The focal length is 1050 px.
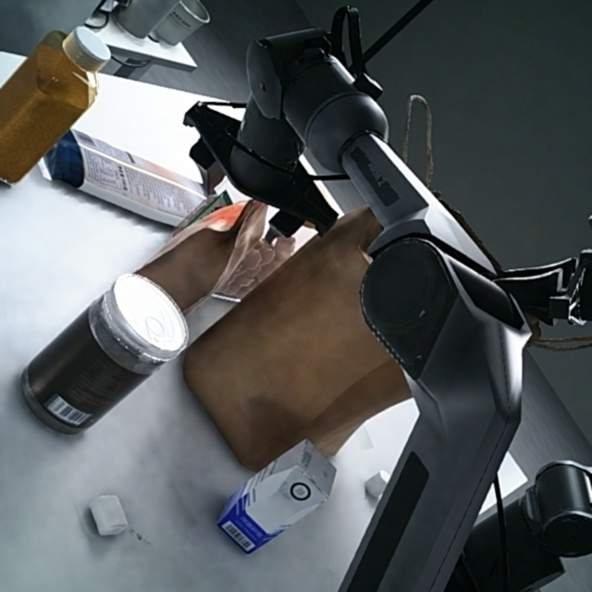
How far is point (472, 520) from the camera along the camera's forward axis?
607mm

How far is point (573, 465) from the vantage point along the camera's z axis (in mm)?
1175

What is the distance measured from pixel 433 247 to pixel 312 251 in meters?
0.354

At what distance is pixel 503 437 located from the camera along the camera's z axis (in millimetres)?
602

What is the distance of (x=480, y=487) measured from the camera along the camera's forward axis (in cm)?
60.1

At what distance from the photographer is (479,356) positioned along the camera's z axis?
0.596 m

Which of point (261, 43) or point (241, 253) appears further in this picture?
point (241, 253)

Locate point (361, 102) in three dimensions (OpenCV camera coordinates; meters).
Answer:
(0.045, -0.134, 0.727)

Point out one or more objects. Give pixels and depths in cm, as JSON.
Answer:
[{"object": "yellow bottle", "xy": [44, 91], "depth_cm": 94.4}, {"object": "bottle cap", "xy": [81, 33], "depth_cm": 95.7}, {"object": "small white box", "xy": [301, 464], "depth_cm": 88.4}, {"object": "dark can", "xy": [72, 366], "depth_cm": 81.1}]

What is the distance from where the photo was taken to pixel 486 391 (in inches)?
23.31

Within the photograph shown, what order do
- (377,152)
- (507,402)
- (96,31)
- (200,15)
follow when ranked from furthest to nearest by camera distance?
1. (200,15)
2. (96,31)
3. (377,152)
4. (507,402)

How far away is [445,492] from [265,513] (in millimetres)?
340

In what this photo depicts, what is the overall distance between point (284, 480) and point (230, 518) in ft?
0.219

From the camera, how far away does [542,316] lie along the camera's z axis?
3.426ft

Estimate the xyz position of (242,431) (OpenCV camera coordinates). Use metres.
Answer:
(-0.050, 0.129, 0.997)

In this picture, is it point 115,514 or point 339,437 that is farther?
point 339,437

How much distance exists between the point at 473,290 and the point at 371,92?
193 millimetres

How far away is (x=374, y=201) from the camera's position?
2.250ft
